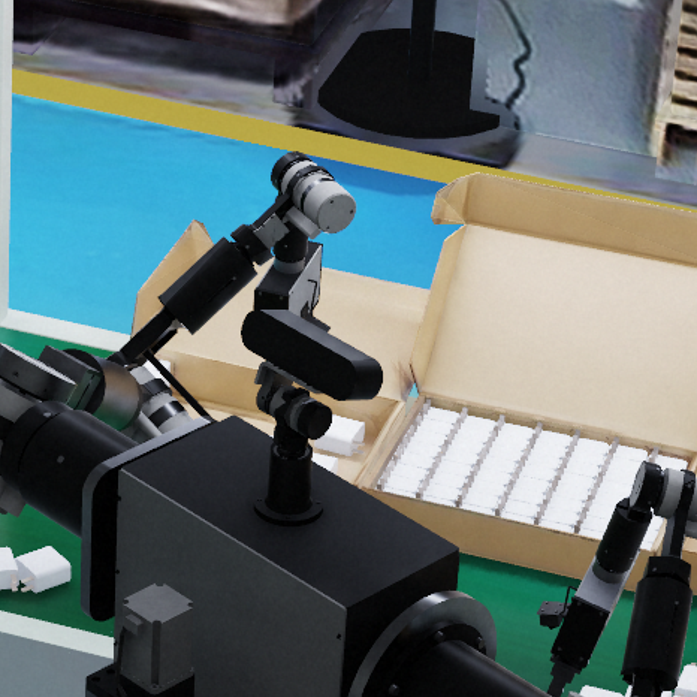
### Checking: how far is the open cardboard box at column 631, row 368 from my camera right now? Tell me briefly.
I'd say 4.76 meters.

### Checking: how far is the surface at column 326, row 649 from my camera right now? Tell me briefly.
I'd say 3.61 meters.

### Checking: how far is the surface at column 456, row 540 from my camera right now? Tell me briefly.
I'd say 4.58 meters.

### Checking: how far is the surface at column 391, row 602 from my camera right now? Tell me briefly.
I'd say 3.62 meters.

